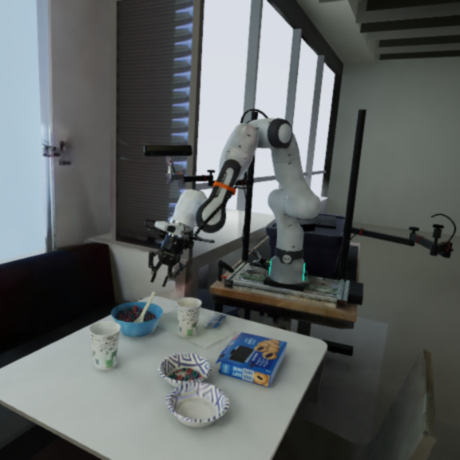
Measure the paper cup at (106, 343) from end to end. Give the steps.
True size ≈ 13.5 cm
Edge pixels: (103, 321), (111, 368)
Size in pixels = √((111 − 103)² + (368 − 321)²) = 48 px
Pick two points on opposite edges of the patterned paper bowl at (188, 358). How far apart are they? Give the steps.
True size ≈ 14.8 cm
Edge pixels: (158, 373), (210, 363)
Size in pixels = √((210 − 158)² + (373 − 363)²) = 53 px
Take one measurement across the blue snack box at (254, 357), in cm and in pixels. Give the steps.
True size ≈ 16.6 cm
Edge pixels: (224, 349), (279, 365)
Size in pixels = √((279 − 224)² + (365 − 349)²) = 57 px
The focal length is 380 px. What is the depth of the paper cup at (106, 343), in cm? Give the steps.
Depth = focal length × true size ÷ size in pixels = 380 × 13.5 ÷ 48 = 106.9 cm
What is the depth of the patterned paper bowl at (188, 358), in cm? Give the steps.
Depth = focal length × true size ÷ size in pixels = 380 × 14.8 ÷ 53 = 106.1 cm
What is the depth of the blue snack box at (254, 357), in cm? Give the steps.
Depth = focal length × true size ÷ size in pixels = 380 × 16.6 ÷ 57 = 110.7 cm
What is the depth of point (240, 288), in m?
1.655
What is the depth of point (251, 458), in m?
0.790
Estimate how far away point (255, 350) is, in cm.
114.1
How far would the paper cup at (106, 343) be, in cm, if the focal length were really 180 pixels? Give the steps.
Depth = focal length × true size ÷ size in pixels = 180 × 13.5 ÷ 48 = 50.6 cm
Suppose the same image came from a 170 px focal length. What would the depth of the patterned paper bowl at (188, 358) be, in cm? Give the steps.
Depth = focal length × true size ÷ size in pixels = 170 × 14.8 ÷ 53 = 47.5 cm
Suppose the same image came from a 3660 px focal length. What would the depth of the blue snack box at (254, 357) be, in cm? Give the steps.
Depth = focal length × true size ÷ size in pixels = 3660 × 16.6 ÷ 57 = 1065.9 cm
